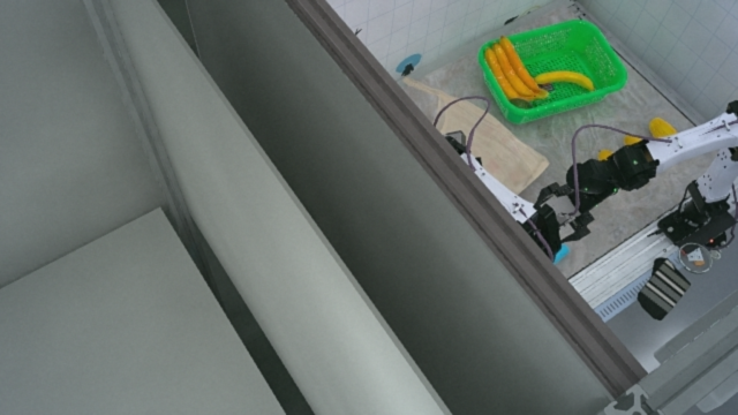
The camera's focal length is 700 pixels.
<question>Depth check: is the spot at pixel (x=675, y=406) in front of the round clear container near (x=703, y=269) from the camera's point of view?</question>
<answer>Yes</answer>
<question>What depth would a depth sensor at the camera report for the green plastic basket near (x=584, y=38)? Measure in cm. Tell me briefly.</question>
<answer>204 cm, roughly.</answer>
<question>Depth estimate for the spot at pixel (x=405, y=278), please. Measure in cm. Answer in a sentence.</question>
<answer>The depth is 101 cm.</answer>
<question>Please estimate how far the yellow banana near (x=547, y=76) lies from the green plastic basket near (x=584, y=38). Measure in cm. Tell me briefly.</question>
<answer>~17 cm</answer>
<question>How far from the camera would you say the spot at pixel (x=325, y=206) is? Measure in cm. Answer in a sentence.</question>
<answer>The spot at pixel (x=325, y=206) sits about 120 cm away.</answer>
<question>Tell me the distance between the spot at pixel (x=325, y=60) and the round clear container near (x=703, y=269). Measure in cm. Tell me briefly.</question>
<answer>Close to 130 cm.</answer>
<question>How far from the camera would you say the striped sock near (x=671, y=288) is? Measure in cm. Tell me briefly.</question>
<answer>Maybe 171 cm.</answer>
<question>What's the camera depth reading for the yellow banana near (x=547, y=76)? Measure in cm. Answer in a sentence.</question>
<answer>It's 199 cm away.</answer>
